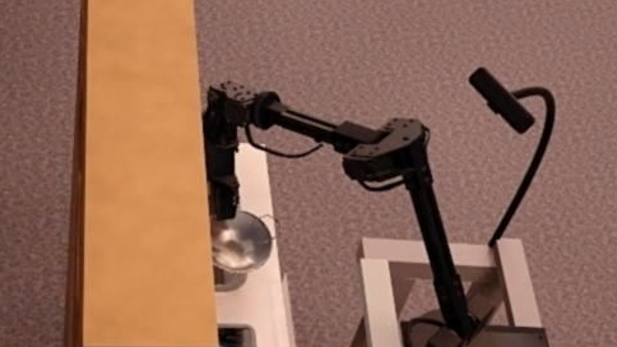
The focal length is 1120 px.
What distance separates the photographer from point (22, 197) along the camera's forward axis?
2362mm

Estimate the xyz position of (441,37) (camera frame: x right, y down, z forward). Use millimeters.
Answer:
(354, -361, 2984)

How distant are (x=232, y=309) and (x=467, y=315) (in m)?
0.323

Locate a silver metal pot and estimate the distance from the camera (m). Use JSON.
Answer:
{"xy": [231, 254], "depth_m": 1.513}

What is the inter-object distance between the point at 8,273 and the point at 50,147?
35.2 cm

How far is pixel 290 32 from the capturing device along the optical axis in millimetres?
2878

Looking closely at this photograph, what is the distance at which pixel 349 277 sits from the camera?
2389 millimetres

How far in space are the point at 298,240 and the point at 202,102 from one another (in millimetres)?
446

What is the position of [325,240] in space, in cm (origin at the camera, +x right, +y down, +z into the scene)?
(3.8, 14.6, 244.4)

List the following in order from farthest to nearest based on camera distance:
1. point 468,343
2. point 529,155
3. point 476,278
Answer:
point 529,155
point 476,278
point 468,343

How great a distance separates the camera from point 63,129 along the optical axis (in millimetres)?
2510

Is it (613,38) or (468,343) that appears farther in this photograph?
(613,38)

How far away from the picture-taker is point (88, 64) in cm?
113.5

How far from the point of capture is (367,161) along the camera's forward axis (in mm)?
1258

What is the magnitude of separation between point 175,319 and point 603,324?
168.1cm

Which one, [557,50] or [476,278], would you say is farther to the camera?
[557,50]

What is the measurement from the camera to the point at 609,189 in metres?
2.724

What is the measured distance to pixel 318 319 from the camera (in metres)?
2.300
